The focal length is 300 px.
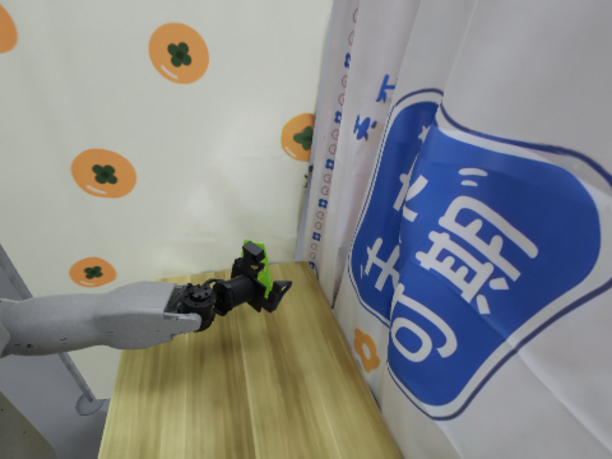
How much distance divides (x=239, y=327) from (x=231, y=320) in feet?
0.109

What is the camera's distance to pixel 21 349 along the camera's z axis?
1.508 feet

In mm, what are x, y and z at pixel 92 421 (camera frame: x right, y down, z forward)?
(-942, 841, 1221)

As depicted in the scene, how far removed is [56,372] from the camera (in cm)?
136.3

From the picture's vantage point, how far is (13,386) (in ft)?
4.219

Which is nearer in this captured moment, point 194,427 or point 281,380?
point 194,427

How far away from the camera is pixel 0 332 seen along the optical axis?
0.352 m

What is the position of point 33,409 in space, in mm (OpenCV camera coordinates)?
(-1222, 807, 1223)

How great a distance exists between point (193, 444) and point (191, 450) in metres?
0.011

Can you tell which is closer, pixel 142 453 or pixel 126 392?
pixel 142 453

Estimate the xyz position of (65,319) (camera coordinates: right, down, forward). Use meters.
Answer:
(-0.407, 0.152, 0.466)

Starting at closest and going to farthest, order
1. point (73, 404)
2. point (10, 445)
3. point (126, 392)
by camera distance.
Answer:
point (10, 445), point (126, 392), point (73, 404)

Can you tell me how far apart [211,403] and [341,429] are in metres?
0.298

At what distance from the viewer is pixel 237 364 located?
2.469ft

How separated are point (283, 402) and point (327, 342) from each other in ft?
0.669

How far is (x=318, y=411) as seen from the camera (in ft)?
2.246

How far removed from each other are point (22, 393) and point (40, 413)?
161 millimetres

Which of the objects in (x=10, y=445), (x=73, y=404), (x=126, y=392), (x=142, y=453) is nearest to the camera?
(x=10, y=445)

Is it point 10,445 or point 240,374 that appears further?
point 240,374

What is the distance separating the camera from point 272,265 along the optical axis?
1.078 meters

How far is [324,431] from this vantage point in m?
0.652

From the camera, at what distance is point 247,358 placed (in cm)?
76.8

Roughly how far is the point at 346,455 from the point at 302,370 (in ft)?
0.653
